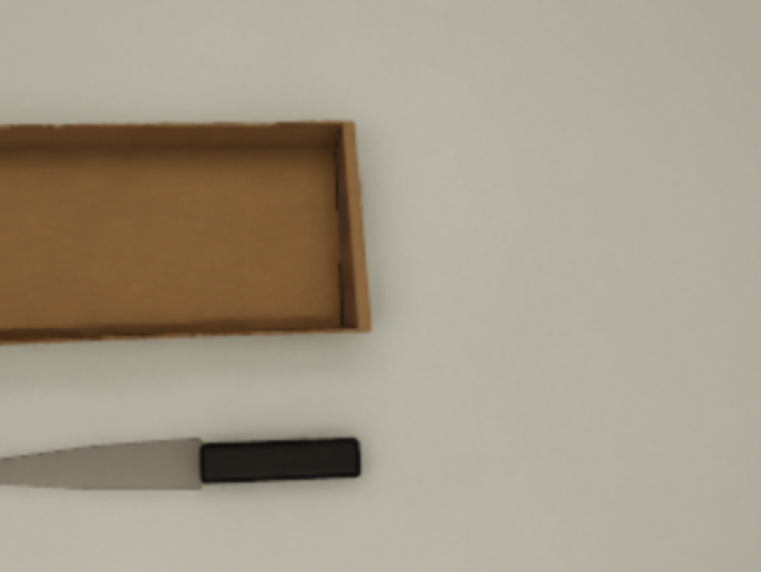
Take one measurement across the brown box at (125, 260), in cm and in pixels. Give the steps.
Real size ≈ 12.4 cm
Opposite edges: (124, 124), (127, 340)
Apparent size = √((127 − 124)² + (340 − 124)²) = 216 px
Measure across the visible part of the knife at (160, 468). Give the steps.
Real size ≈ 2.6 cm
Opposite edges: (160, 440), (160, 489)
Apparent size = 489 − 440 = 49 px
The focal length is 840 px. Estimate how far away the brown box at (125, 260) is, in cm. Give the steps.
Distance from the camera = focal length × real size ÷ apparent size = 840 × 12.4 ÷ 216 = 48.2 cm
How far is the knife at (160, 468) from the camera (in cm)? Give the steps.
Distance from the camera = focal length × real size ÷ apparent size = 840 × 2.6 ÷ 49 = 44.6 cm
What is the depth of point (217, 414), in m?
0.48
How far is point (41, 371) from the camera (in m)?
0.48
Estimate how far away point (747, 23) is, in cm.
56.7
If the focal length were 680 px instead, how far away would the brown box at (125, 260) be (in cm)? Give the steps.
Distance from the camera = focal length × real size ÷ apparent size = 680 × 12.4 ÷ 216 = 39.0 cm
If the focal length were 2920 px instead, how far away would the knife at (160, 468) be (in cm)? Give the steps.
Distance from the camera = focal length × real size ÷ apparent size = 2920 × 2.6 ÷ 49 = 154.9 cm
